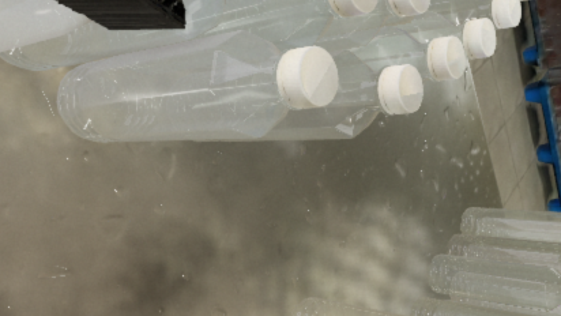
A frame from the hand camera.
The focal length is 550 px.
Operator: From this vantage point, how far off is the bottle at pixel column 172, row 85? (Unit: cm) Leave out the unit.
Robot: 30.6
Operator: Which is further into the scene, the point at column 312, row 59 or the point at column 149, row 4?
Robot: point at column 312, row 59
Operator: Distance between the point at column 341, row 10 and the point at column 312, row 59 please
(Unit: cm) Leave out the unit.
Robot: 4.8
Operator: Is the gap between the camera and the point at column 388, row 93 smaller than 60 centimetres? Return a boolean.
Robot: true
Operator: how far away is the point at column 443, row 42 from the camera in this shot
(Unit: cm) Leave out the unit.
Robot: 36.1
